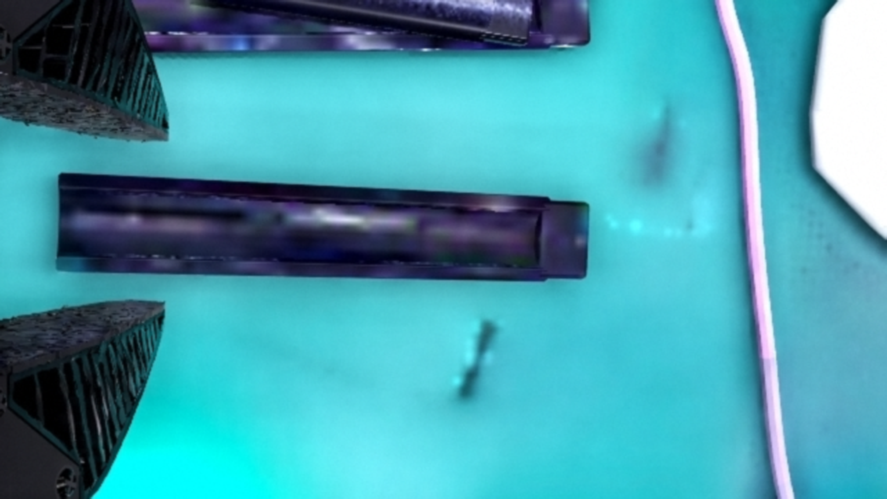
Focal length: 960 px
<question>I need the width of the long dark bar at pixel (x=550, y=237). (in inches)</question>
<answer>1</answer>
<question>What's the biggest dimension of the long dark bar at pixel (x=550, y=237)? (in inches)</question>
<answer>5</answer>
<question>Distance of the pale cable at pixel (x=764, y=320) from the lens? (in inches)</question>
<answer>11</answer>
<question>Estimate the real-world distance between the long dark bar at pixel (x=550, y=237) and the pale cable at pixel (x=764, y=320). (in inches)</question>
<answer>3</answer>
